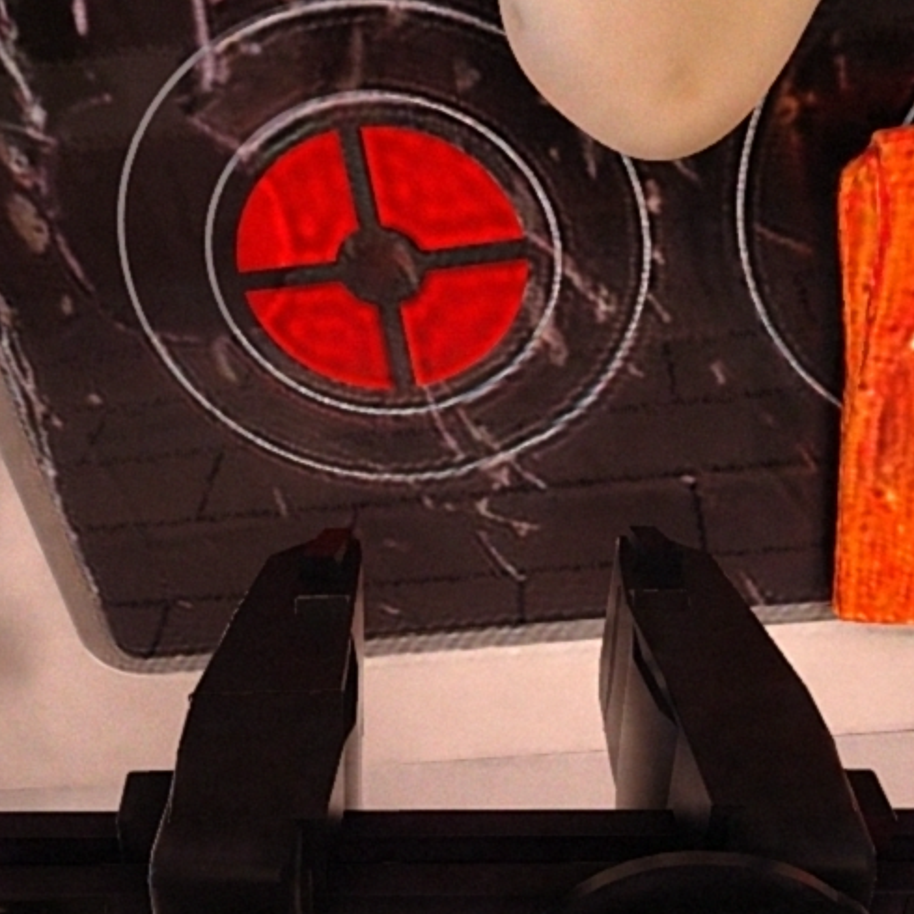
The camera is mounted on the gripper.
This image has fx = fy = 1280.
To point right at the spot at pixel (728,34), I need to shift 0.03 m to the right and 0.06 m up.
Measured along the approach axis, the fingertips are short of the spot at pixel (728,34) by 0.04 m.
